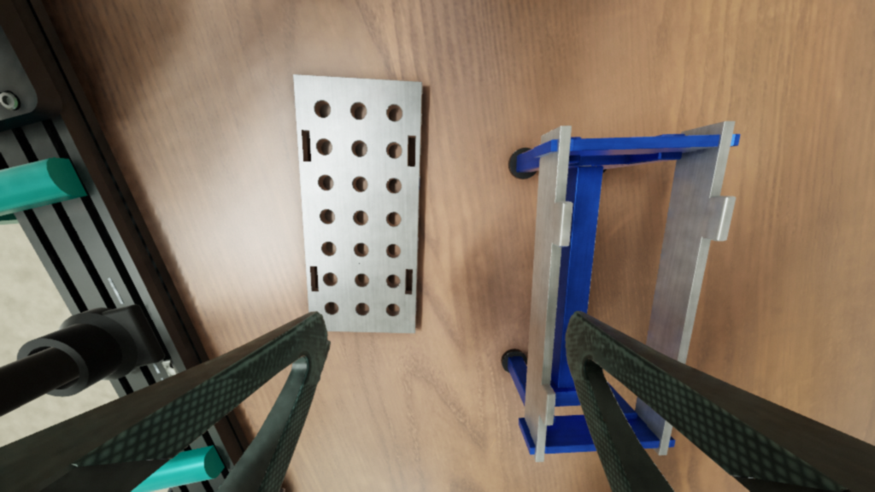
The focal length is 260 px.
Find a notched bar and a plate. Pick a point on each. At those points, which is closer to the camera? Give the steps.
Notched bar: pixel (698, 210), depth ≈ 12.3 cm
Plate: pixel (308, 104), depth ≈ 17.0 cm
Depths: 12.3 < 17.0
Closer to the camera: notched bar
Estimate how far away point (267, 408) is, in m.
0.228
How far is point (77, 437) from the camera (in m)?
0.038
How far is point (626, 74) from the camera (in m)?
0.179
